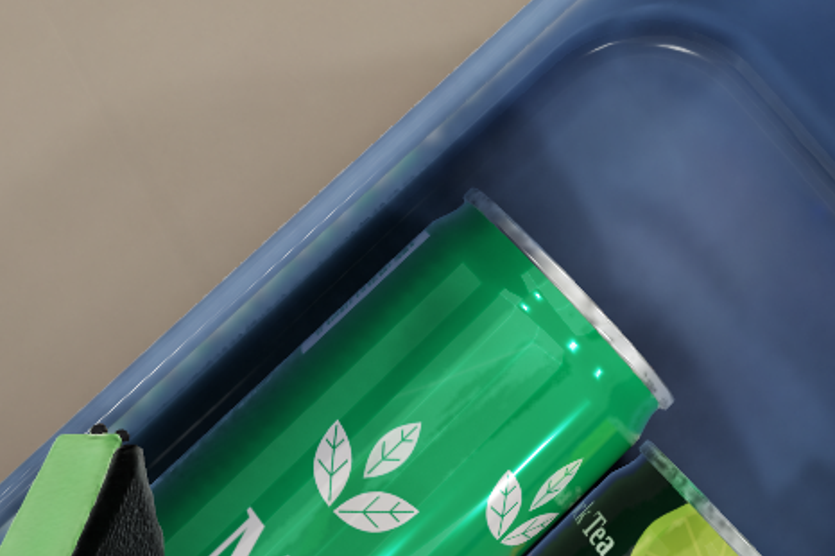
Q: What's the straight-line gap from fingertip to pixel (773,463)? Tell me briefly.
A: The gap is 12cm.
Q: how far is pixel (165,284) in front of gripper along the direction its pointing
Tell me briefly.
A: About 9cm, forward only.
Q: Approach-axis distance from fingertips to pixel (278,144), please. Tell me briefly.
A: Around 10cm forward.
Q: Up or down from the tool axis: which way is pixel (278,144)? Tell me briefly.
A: The gripper should go down.
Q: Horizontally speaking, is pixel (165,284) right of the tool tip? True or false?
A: False
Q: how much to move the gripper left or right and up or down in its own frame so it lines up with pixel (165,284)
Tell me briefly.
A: Shift 7cm left and 4cm down.
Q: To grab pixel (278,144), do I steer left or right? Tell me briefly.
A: Left, judging by the image.
